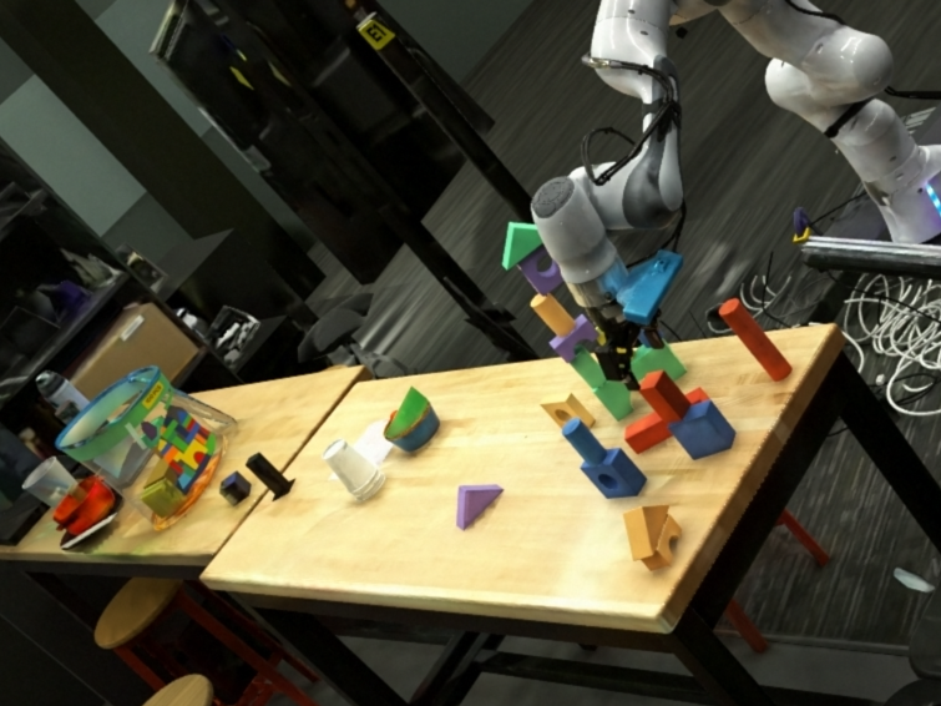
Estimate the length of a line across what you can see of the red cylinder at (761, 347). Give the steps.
Real size ≈ 15.8 cm
Endpoints: (725, 302), (785, 377)
Size in pixels = √((785 − 725)² + (377 − 302)²) = 96 px
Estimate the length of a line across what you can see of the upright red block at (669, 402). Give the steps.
Real size ≈ 8.7 cm
Endpoints: (646, 375), (682, 418)
Size in pixels = √((682 − 646)² + (418 − 375)²) = 56 px
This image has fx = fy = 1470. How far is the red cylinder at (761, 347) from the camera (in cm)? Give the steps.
Depth = focal length × real size / size in pixels = 1470 × 15.8 / 96 = 241.9 cm
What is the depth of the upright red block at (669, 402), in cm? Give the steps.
Depth = focal length × real size / size in pixels = 1470 × 8.7 / 56 = 228.4 cm
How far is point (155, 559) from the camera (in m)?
3.510
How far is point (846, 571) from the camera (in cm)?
346.5
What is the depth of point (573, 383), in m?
2.783
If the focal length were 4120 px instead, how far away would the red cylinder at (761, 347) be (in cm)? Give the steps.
Depth = focal length × real size / size in pixels = 4120 × 15.8 / 96 = 678.1 cm
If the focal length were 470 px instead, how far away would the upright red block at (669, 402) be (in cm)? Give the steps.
Depth = focal length × real size / size in pixels = 470 × 8.7 / 56 = 73.0 cm
